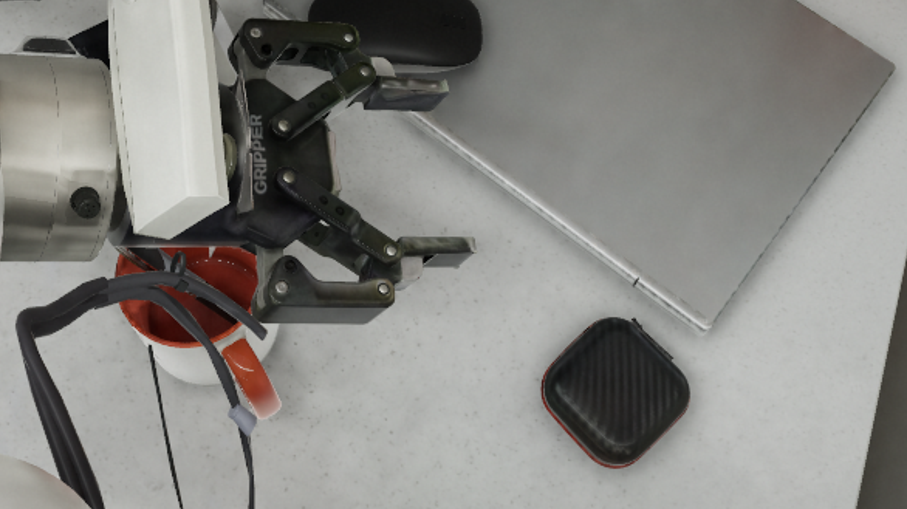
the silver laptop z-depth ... 85.5 cm
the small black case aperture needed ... 7.8 cm
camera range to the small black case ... 75.5 cm
